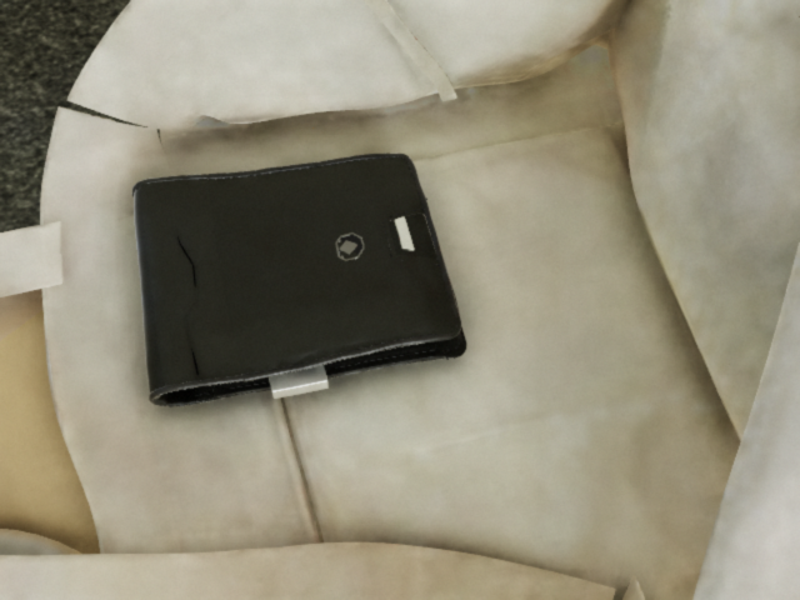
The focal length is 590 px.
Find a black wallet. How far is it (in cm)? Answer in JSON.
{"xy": [219, 244], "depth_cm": 21.1}
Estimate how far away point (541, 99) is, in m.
0.300
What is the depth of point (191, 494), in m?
0.198
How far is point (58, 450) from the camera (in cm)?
21.1
